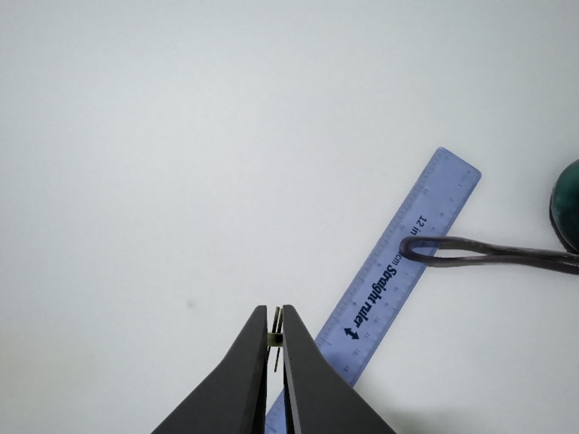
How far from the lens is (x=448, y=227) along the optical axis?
0.626 feet

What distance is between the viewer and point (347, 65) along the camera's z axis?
0.205 meters

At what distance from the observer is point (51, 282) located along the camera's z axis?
0.181m

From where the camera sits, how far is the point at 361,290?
0.184 metres

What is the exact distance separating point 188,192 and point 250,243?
0.153ft

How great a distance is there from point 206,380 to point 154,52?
7.96 inches

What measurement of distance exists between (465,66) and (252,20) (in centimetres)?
13.6

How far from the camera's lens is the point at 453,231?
0.193 meters

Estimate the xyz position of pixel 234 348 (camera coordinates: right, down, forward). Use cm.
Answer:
(-1.2, 3.0, 7.5)

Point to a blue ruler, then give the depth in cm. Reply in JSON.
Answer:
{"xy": [439, 213], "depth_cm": 19.1}

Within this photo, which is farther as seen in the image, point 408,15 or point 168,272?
point 408,15

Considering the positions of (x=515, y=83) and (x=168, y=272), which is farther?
(x=515, y=83)

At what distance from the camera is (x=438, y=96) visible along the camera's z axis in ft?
0.669

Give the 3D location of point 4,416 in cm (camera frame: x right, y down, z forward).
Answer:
(-14.7, 10.3, 17.1)

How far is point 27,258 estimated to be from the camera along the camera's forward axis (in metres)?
0.182

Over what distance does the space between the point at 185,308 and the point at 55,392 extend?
3.07 inches

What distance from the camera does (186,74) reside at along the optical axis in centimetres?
20.0
